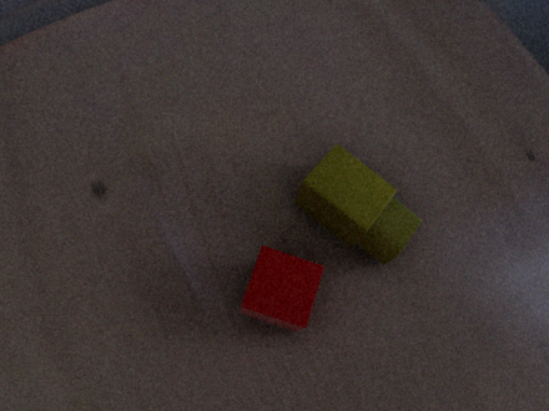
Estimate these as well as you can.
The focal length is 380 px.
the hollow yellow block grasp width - 4 cm
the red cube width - 3 cm
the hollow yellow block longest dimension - 6 cm
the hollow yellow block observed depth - 19 cm
